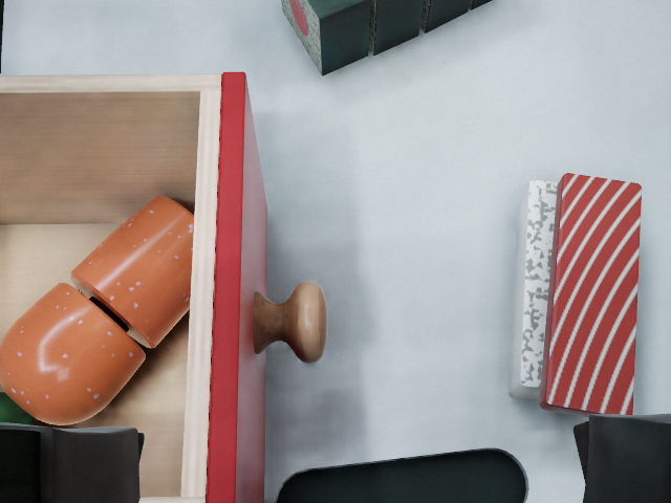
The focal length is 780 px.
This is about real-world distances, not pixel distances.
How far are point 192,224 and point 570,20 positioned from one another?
179 mm

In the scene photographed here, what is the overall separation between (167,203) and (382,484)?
0.116m

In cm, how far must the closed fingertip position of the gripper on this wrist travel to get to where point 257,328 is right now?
10.7

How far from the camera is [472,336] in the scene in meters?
0.271

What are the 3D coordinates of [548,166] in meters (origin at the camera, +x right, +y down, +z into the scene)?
(0.080, -0.032, 0.295)

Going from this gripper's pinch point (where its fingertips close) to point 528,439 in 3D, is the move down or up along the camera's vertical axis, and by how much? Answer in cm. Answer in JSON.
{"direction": "down", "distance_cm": 3.5}

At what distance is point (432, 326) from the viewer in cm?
27.3

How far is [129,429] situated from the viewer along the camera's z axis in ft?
0.345

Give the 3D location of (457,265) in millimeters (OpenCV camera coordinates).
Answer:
(44, 5, 281)

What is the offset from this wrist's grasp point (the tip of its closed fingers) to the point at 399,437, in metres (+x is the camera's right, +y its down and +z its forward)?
(0.018, 0.034, 0.145)

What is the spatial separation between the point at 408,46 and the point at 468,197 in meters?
0.070

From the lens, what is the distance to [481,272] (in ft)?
0.918

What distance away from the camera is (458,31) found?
1.043 feet

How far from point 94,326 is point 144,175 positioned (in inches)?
1.99

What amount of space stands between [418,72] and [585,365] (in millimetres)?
136

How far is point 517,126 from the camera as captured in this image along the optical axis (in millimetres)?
302

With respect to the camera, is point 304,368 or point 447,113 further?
point 447,113

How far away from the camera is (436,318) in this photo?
274 mm

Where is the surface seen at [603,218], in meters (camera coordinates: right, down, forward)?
(0.087, -0.011, 0.253)

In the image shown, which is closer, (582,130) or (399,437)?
(399,437)

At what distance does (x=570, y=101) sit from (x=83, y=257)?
193 millimetres

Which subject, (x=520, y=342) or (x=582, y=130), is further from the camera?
(x=582, y=130)

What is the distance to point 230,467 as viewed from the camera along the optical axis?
0.558 feet

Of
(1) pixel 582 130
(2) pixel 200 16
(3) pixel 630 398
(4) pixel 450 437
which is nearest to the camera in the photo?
(3) pixel 630 398

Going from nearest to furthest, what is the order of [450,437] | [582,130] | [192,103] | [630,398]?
[192,103], [630,398], [450,437], [582,130]

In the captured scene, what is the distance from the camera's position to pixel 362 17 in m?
0.288

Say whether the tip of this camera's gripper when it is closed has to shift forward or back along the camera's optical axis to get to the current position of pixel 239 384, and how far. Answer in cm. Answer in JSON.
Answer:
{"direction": "forward", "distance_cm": 6.6}
